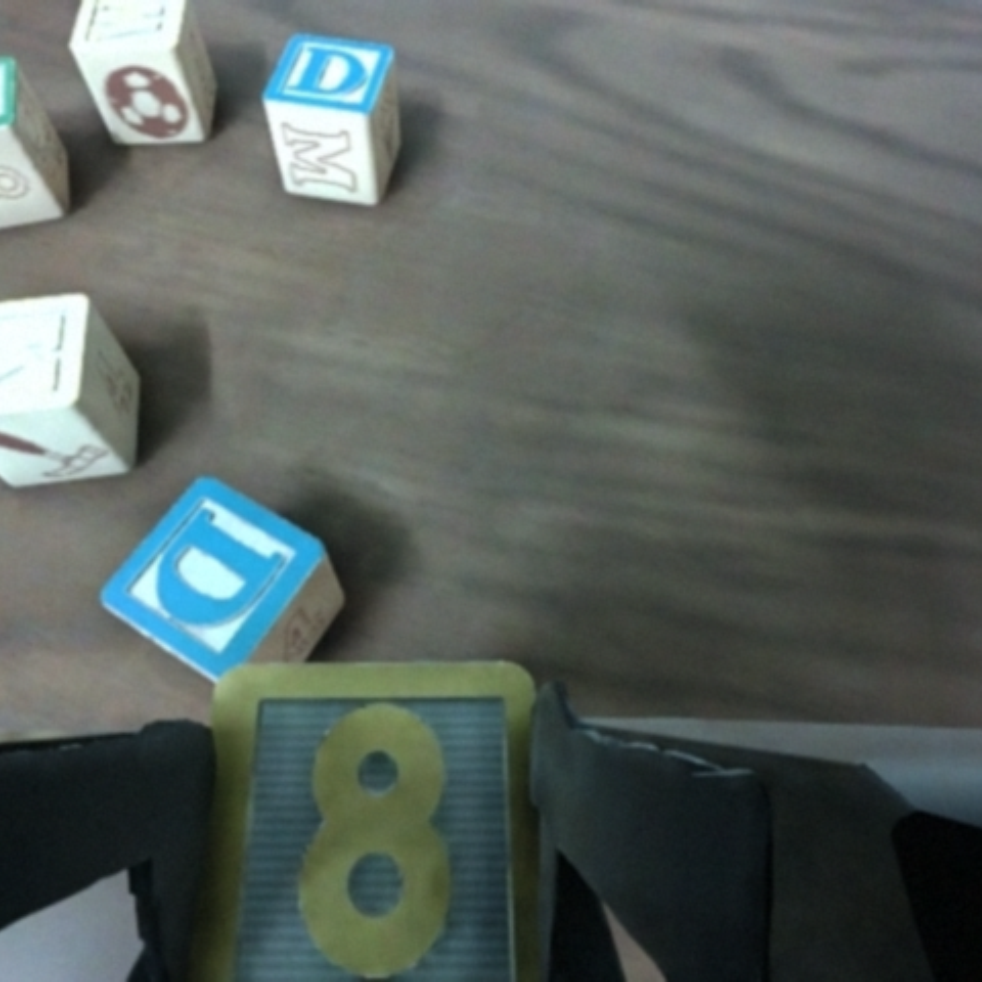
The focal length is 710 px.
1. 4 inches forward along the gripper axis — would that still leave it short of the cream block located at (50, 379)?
no
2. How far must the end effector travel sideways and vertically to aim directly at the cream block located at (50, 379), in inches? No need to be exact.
left: 3 inches, up: 2 inches
